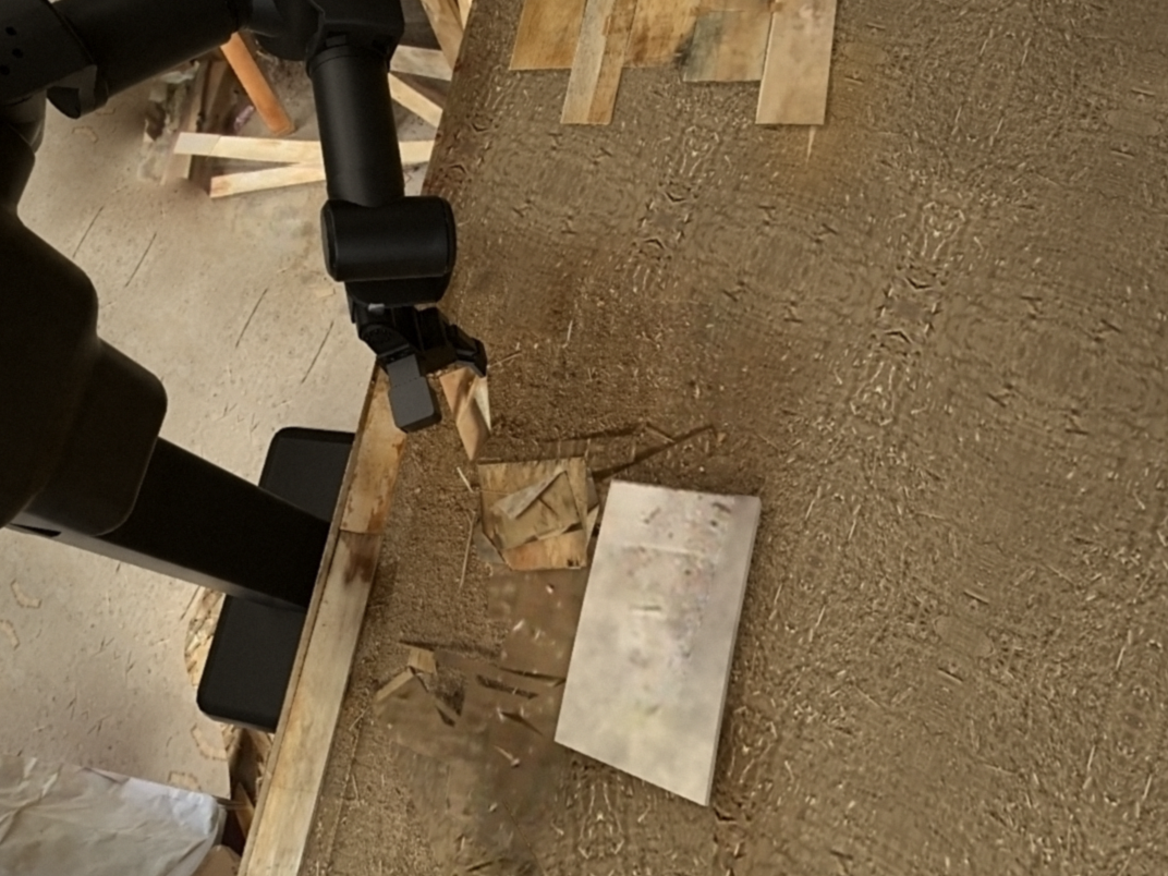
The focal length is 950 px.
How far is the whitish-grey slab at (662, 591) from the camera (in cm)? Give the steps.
Physical span ≈ 31.8 cm
Edges: (631, 774), (681, 487)
Span in the image = √((681 − 631)² + (774 − 487)²) = 291 px
Depth = focal length × physical span / span in the image = 950 × 31.8 / 291 = 103.8 cm
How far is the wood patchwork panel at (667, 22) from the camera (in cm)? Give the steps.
Physical span ≈ 46.1 cm
Edges: (519, 22), (834, 22)
Span in the image = 834 − 519 = 315 px
Depth = focal length × physical span / span in the image = 950 × 46.1 / 315 = 139.0 cm
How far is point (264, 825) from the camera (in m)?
1.130
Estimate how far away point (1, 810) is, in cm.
155.7
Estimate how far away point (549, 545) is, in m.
1.142
